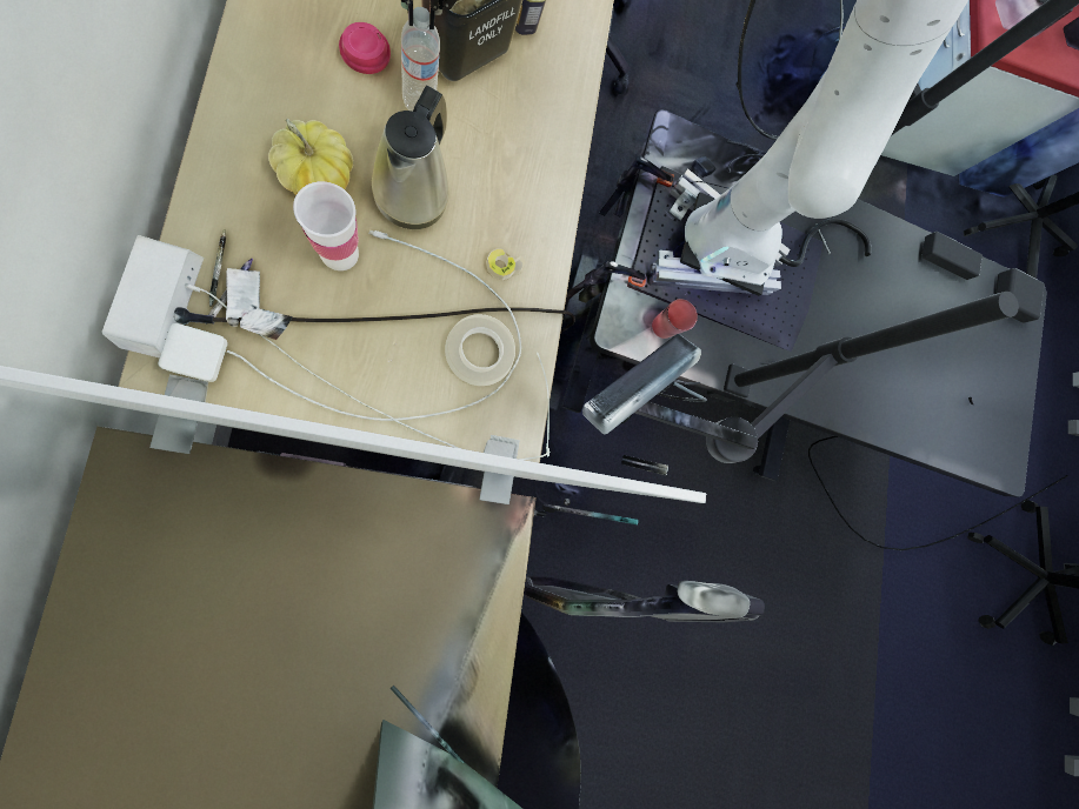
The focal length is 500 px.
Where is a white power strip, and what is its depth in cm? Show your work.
Location: (148, 279)
Edges: (132, 351), (171, 244)
Size in pixels = sqrt((171 - 132)**2 + (351 - 244)**2) = 114 px
Real size ~ 18.7 cm
Distance from the camera = focal length * real size / size in pixels = 500 * 18.7 / 114 = 82.0 cm
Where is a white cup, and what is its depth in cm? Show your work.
Location: (333, 221)
Edges: (309, 184), (355, 263)
Size in pixels = sqrt((355 - 309)**2 + (263 - 184)**2) = 91 px
Real size ~ 16.3 cm
Distance from the camera = focal length * real size / size in pixels = 500 * 16.3 / 91 = 89.6 cm
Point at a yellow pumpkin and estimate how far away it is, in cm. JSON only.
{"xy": [319, 156], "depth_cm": 88.1}
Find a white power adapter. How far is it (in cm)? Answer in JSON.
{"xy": [200, 363], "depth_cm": 82.7}
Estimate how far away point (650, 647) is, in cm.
184.4
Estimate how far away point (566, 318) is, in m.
1.899
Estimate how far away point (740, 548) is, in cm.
197.1
